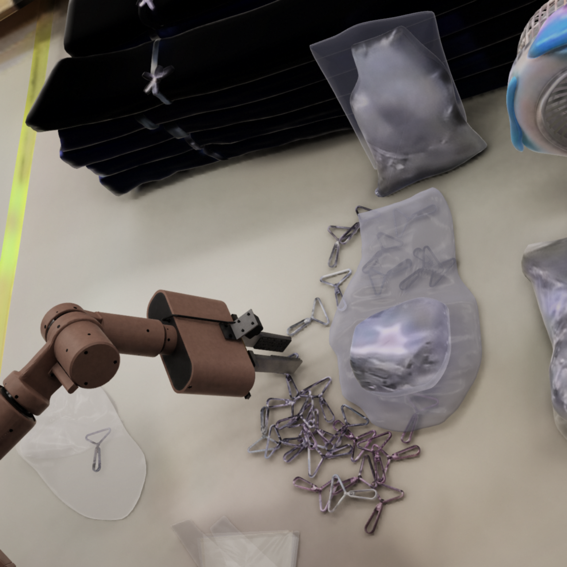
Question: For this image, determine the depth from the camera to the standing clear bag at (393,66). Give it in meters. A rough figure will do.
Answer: 1.4 meters.

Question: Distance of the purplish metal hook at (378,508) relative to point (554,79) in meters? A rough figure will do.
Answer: 0.5 meters.

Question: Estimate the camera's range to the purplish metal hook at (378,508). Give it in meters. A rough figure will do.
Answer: 1.3 meters.

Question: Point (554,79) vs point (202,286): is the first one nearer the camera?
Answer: Yes.

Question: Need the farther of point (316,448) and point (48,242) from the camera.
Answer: Point (48,242).

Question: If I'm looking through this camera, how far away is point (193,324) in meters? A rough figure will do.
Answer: 1.4 meters.

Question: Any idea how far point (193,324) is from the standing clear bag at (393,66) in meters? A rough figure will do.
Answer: 0.4 meters.

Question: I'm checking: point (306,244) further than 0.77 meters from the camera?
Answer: Yes.

